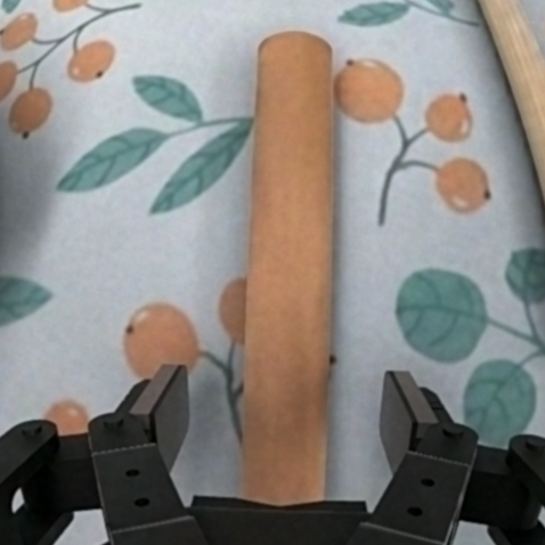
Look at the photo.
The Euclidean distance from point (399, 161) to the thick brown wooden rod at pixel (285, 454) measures 114 millimeters.
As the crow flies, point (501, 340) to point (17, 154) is 204 millimeters.
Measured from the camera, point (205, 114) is 194 millimeters away.
